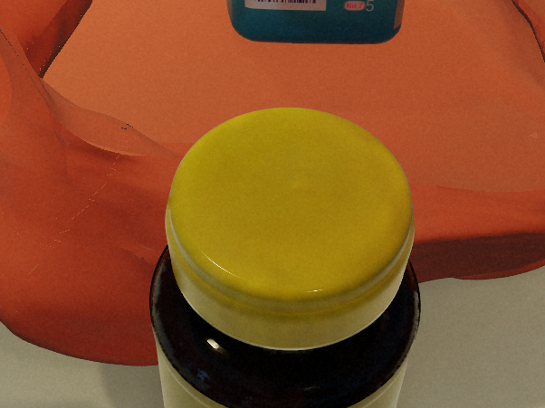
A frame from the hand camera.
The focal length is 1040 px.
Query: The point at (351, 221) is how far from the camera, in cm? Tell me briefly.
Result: The z-distance from the camera to the point at (351, 221) is 16.3 cm.
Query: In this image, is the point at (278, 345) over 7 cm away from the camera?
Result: yes
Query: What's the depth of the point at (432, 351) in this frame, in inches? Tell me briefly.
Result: In camera coordinates, the point at (432, 351) has a depth of 10.8 in.
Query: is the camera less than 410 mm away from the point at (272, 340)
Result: yes
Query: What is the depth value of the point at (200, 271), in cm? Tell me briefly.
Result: The camera sees the point at (200, 271) at a depth of 16.0 cm.
